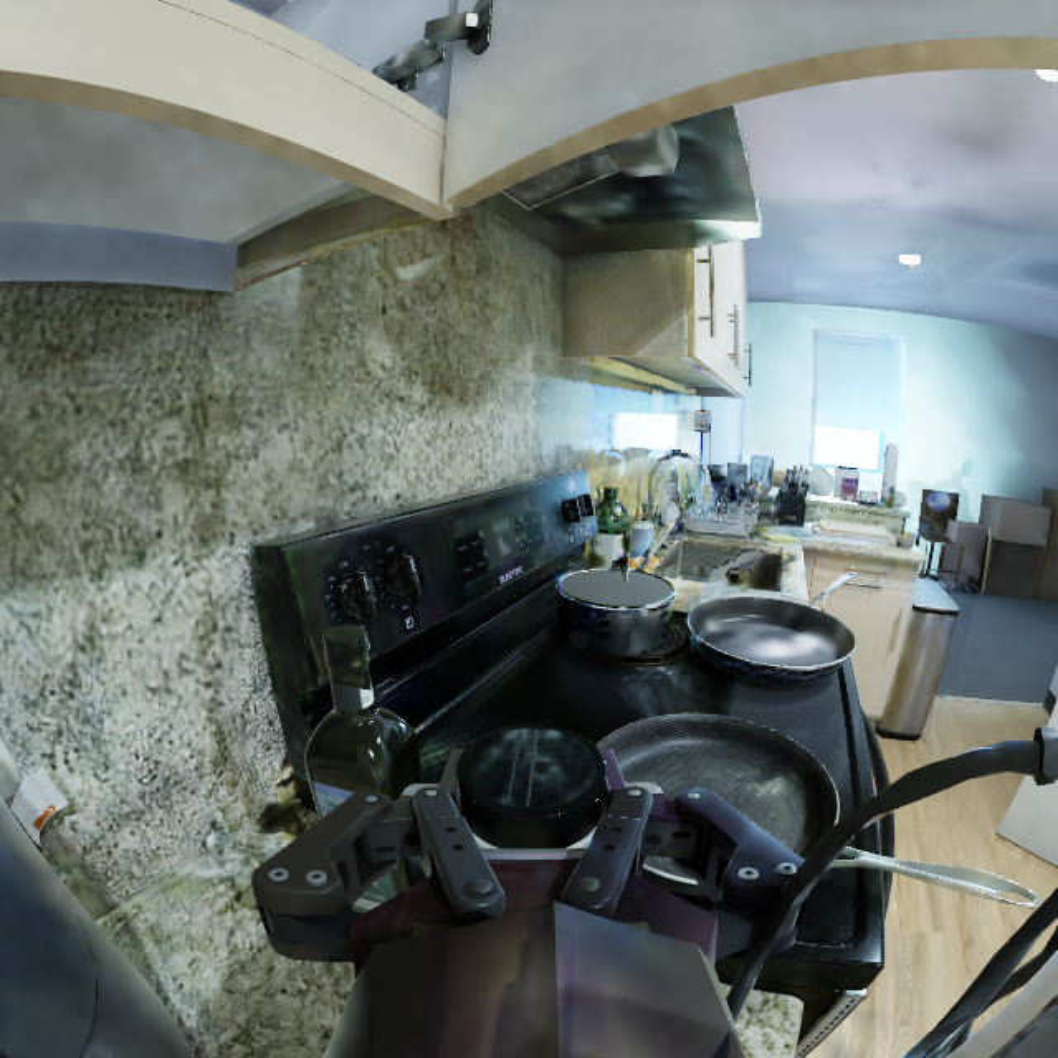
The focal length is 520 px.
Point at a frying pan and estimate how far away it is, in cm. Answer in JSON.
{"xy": [741, 632], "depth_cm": 92.0}
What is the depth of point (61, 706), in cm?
29.5
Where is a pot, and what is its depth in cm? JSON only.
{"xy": [600, 635], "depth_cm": 82.8}
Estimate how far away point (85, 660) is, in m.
0.319
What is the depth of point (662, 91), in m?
0.150
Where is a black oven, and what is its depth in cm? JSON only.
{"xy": [815, 1038], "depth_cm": 27.0}
